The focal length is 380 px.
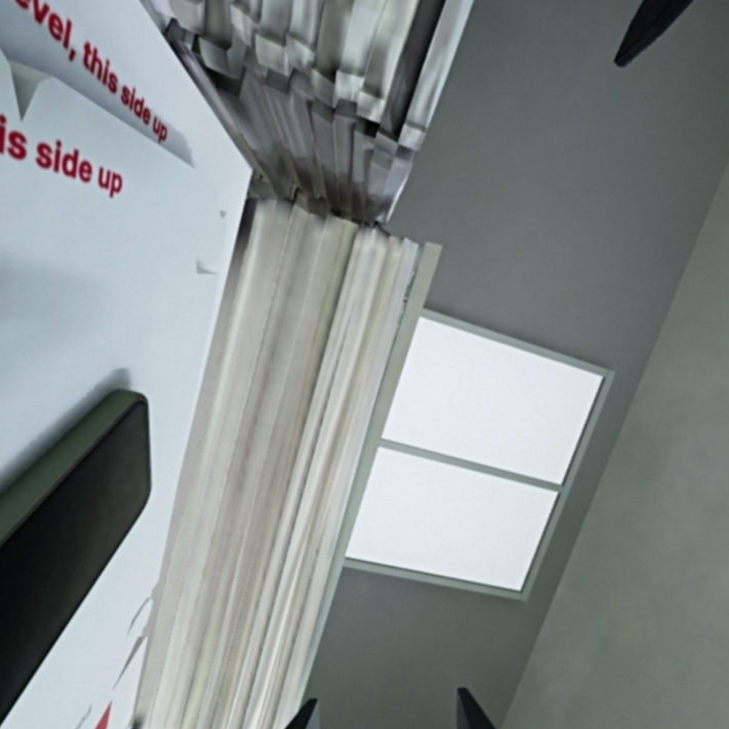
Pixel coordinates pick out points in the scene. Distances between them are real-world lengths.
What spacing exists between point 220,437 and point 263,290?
0.161 metres

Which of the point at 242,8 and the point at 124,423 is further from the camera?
the point at 242,8

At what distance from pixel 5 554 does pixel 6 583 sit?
12mm

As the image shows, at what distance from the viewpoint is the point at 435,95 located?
28.1 centimetres

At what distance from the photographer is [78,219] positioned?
12.8 centimetres

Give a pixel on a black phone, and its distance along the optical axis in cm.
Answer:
(5, 630), 12.4 cm

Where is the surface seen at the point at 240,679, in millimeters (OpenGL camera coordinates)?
(-147, -384, -452)

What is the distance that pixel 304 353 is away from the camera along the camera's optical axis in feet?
1.370

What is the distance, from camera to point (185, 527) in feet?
1.408

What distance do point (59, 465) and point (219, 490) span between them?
316 millimetres

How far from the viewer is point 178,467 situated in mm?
283

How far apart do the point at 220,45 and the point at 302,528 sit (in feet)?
1.387

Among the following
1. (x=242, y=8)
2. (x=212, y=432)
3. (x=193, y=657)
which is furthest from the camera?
(x=193, y=657)

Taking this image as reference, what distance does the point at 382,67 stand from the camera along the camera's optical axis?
0.270 meters

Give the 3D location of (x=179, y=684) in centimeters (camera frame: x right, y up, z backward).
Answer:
(-22.0, -39.0, -45.9)

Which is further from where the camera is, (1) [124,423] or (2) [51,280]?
(1) [124,423]

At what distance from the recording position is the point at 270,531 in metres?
0.436

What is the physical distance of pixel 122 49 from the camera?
0.154 m
